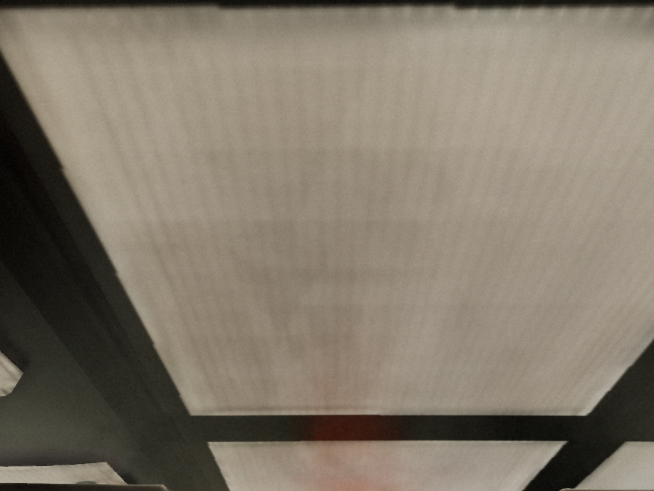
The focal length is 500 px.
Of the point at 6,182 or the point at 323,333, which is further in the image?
the point at 323,333

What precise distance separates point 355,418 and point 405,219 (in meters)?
0.061

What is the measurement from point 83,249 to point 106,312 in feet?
0.050

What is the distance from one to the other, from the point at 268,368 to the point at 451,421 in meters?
0.044

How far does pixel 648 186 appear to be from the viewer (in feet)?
0.192

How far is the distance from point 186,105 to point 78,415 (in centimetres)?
8.8

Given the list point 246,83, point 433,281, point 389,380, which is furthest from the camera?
point 389,380

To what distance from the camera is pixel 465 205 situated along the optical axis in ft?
0.202

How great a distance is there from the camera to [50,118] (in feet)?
0.177

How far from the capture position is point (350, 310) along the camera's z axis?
7.9 cm

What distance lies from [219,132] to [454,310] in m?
0.046

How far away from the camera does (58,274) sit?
0.243 ft

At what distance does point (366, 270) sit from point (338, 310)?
0.011m

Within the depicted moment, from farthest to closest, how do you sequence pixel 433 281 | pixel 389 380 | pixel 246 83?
pixel 389 380 → pixel 433 281 → pixel 246 83

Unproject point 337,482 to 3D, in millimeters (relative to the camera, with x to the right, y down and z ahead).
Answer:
(3, 66, 140)

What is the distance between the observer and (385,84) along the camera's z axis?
0.163ft

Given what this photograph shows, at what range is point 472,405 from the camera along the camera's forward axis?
103mm

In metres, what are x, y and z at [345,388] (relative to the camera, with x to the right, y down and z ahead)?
(0.004, 0.028, 0.098)

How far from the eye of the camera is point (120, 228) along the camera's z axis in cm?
6.6

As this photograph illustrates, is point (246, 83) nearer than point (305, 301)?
Yes

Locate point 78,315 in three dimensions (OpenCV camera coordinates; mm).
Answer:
(-40, 11, 82)

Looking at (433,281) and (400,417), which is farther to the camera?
(400,417)

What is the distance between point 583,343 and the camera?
84 millimetres
